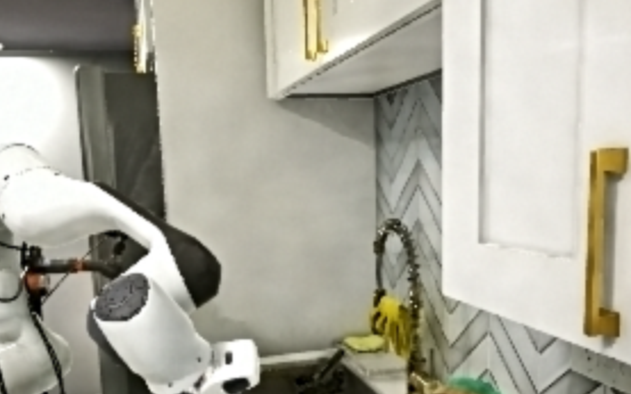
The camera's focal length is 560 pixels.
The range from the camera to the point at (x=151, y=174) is 1.55 meters.
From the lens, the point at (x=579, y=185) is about 0.51 meters away.
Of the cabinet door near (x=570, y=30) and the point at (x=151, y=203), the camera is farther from the point at (x=151, y=203).
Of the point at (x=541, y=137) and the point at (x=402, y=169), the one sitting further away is the point at (x=402, y=169).
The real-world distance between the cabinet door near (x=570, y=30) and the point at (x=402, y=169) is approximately 1.01 meters.
